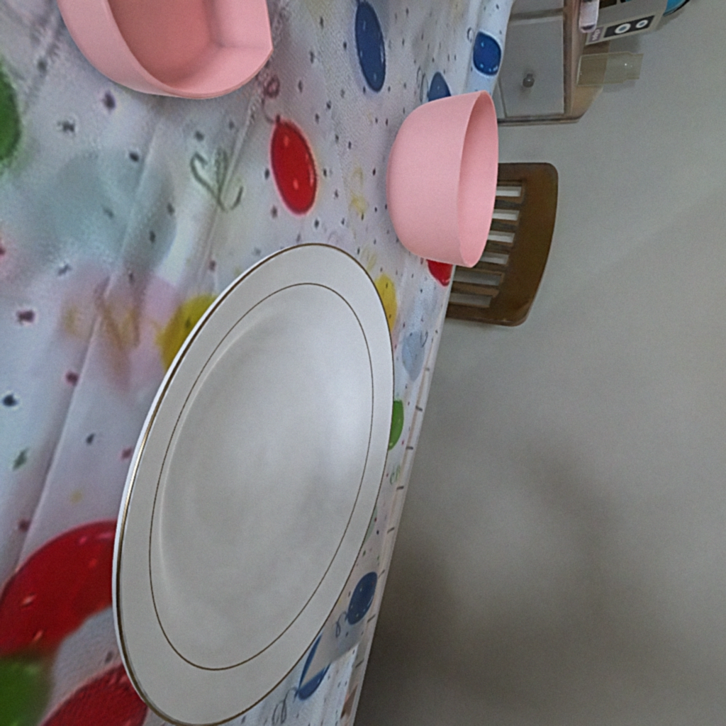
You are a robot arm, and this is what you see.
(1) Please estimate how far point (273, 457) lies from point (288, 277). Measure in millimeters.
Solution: 93
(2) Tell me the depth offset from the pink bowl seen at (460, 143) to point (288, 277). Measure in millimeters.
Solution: -85
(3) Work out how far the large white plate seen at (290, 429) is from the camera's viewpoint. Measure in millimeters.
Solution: 249
